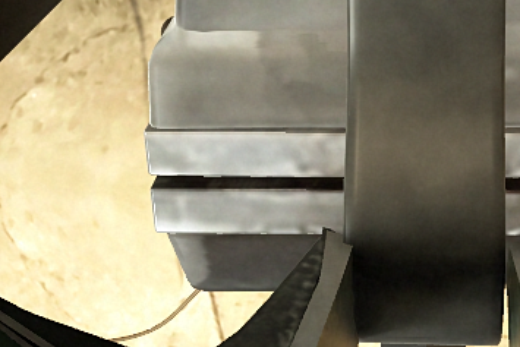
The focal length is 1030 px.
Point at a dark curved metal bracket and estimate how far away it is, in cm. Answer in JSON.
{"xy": [448, 119], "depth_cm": 14.2}
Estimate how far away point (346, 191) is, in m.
0.140
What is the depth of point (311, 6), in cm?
22.0
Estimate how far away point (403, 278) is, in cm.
13.9
